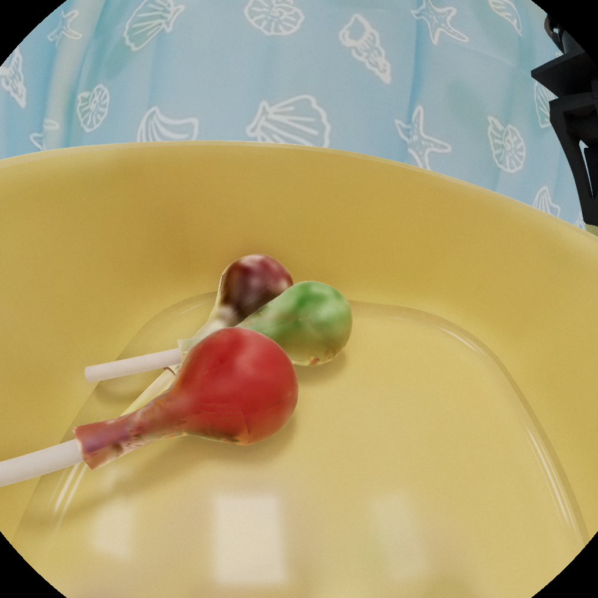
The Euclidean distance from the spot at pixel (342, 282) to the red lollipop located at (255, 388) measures 7.3 centimeters.
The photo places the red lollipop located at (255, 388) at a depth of 4.5 centimeters.
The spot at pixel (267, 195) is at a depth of 9.7 centimeters.
